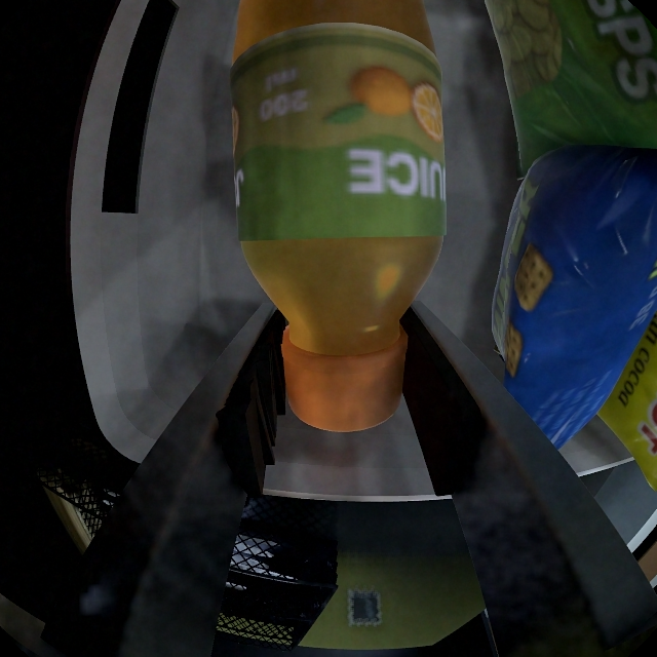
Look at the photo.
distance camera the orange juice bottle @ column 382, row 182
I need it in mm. 42mm
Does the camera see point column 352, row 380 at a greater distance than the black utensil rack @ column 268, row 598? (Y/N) N
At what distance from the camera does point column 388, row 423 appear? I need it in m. 0.118m
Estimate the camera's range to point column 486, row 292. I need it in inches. 5.7in
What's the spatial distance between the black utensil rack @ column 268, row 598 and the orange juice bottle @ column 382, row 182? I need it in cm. 39.3cm
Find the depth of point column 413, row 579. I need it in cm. 23.7cm
